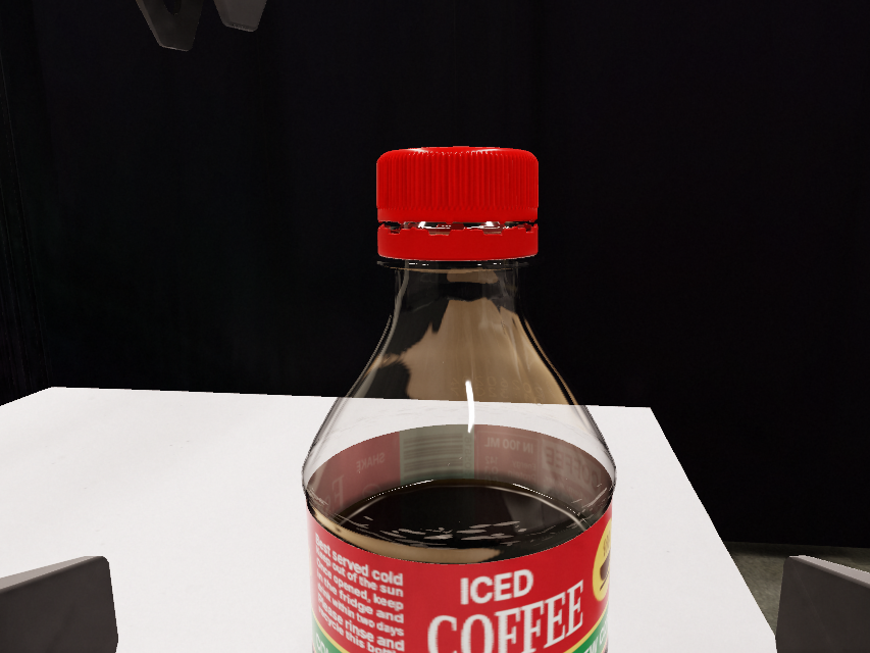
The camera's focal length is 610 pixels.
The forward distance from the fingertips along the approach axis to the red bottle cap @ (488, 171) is 2.9 cm.
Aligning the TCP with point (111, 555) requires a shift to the left.
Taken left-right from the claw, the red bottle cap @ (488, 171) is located 0.6 cm right.
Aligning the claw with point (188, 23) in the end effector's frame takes 12.7 cm left and 13.6 cm up.
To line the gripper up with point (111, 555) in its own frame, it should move 15.2 cm left and 10.0 cm down.
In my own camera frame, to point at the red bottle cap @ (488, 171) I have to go up.
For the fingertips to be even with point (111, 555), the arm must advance 17.0 cm.
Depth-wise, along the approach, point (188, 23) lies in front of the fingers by 23.8 cm.
